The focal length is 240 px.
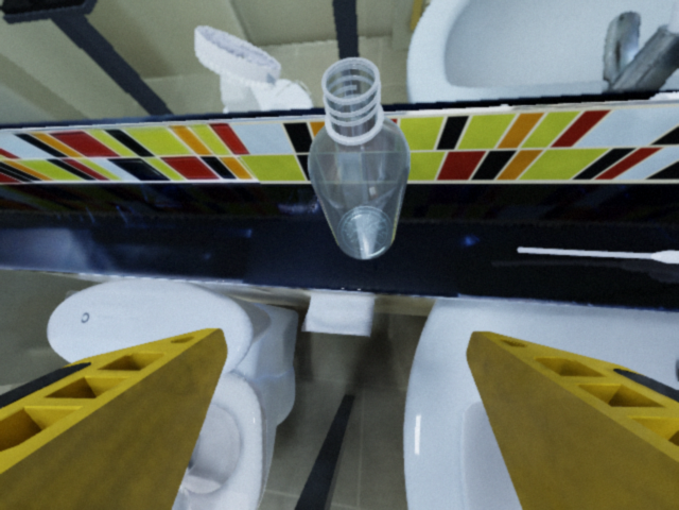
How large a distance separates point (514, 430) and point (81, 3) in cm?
28.0

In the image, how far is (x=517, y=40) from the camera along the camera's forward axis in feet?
0.444

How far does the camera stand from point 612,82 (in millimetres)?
152

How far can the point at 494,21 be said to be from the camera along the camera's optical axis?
128mm

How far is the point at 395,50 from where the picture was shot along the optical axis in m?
0.145

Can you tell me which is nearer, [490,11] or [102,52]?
[490,11]

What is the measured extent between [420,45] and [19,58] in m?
0.273

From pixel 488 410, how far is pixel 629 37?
0.203 m

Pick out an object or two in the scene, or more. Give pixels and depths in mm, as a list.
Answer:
- clear plastic bottle (366, 149): 127 mm

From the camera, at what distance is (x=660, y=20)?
0.122 m

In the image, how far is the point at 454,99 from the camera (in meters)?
0.172

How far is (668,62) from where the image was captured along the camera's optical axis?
0.457 ft

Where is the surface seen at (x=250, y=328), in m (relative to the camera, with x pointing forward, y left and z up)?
(0.435, 0.158, -0.132)

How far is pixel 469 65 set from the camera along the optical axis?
150 mm

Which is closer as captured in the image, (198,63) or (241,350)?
(198,63)

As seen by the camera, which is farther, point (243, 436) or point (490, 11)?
point (243, 436)

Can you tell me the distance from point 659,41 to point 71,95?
15.46 inches

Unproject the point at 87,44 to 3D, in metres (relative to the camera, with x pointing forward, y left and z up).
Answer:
(0.157, 0.162, 0.135)
